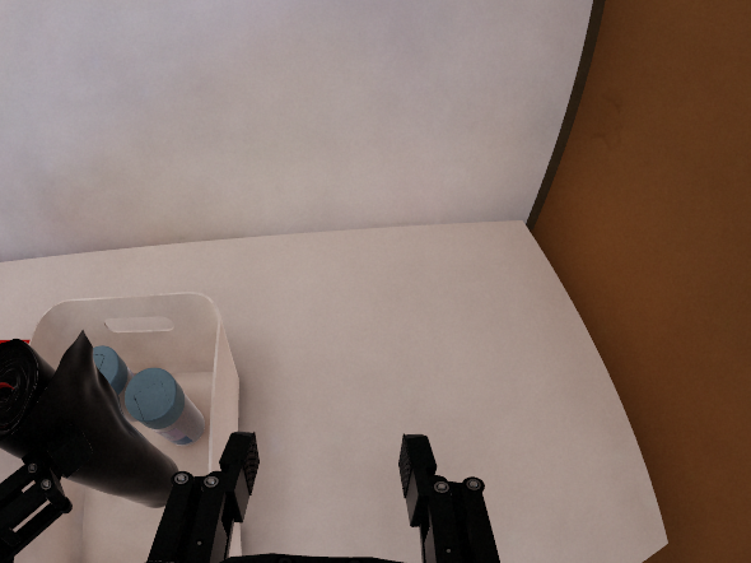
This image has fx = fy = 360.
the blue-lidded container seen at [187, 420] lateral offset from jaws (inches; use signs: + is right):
-5.0
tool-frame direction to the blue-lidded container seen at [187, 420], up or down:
down
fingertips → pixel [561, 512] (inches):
11.5
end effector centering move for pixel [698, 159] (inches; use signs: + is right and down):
[13.5, -5.3]
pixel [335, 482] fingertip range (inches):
7.9
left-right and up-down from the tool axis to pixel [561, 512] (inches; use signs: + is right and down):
[8.3, 7.6]
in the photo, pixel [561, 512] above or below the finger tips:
below
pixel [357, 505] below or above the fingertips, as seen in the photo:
below
